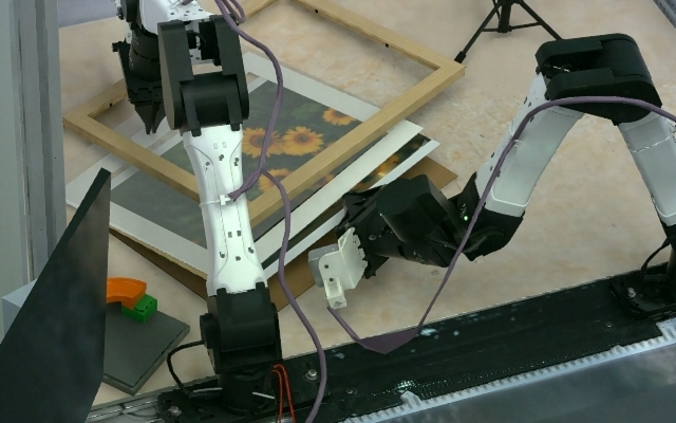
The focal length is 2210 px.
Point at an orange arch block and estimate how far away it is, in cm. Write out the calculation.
Pixel: (127, 288)
Opposite edges: (121, 304), (128, 278)
Span in pixels = sqrt((128 - 121)^2 + (304 - 278)^2) = 27 px
Actual span: about 3.4 cm
Depth = focal length * actual span / span in pixels = 2210 * 3.4 / 27 = 278.3 cm
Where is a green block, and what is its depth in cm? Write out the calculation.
Pixel: (142, 312)
Opposite edges: (127, 316), (157, 302)
Span in pixels = sqrt((157 - 127)^2 + (316 - 302)^2) = 33 px
Actual span: about 4.1 cm
Depth = focal length * actual span / span in pixels = 2210 * 4.1 / 33 = 274.6 cm
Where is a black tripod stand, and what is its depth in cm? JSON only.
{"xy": [503, 26], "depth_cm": 318.6}
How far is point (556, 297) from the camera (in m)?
2.817
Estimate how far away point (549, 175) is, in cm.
299.2
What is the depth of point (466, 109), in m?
3.081
